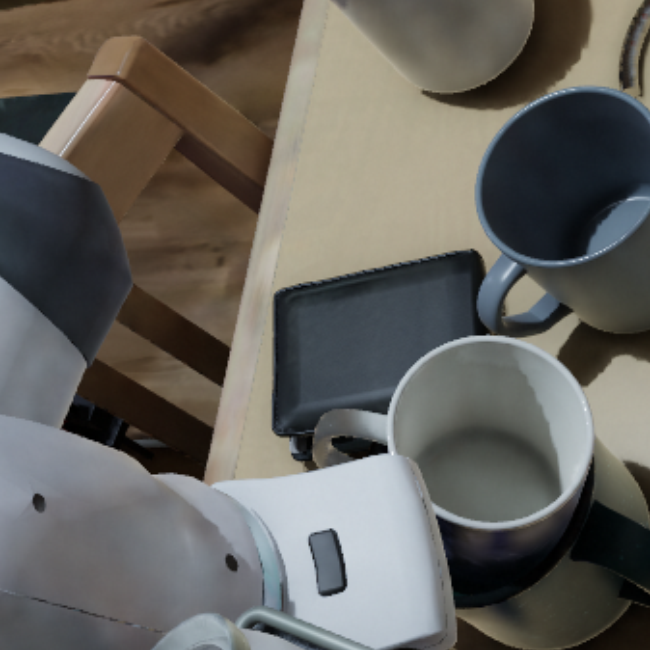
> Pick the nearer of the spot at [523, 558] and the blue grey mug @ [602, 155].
the spot at [523, 558]
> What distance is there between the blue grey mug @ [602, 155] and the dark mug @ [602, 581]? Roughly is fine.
20 centimetres
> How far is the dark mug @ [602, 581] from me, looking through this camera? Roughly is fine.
70 centimetres
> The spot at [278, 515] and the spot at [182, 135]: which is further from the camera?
the spot at [182, 135]
